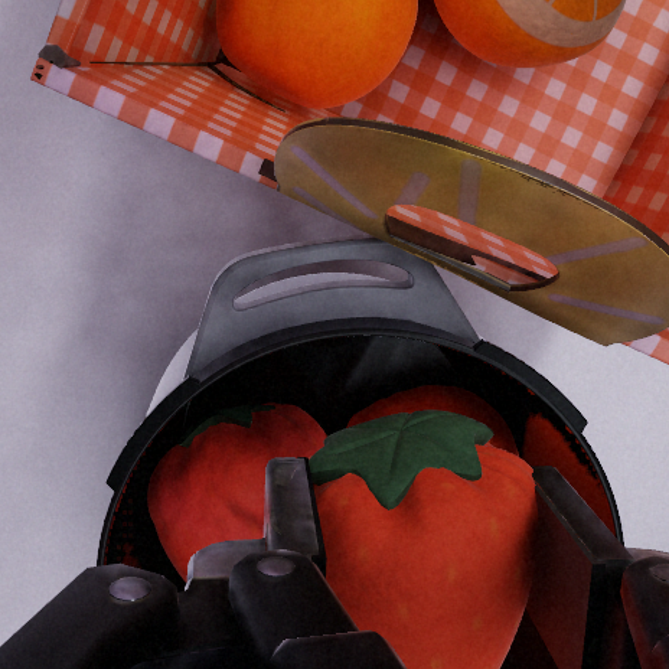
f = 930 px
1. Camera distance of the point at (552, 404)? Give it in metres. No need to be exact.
about 0.20m
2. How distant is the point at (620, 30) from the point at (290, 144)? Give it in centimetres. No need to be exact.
about 15cm
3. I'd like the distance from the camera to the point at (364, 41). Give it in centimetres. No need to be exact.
about 22cm
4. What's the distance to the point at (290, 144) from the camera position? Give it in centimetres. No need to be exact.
about 16cm
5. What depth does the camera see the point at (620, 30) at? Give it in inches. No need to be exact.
about 11in
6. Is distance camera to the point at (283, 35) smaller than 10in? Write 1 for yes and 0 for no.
1
